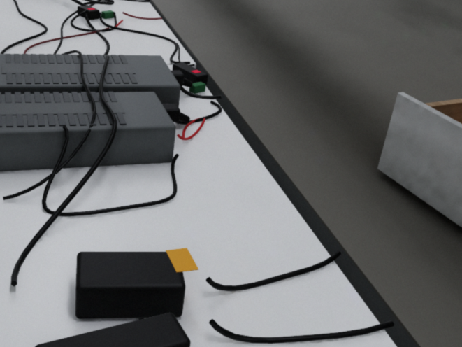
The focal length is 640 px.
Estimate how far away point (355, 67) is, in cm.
110.7
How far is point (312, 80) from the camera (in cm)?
102.8
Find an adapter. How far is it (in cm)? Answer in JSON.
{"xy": [135, 273], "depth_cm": 50.6}
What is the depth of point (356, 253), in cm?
61.3
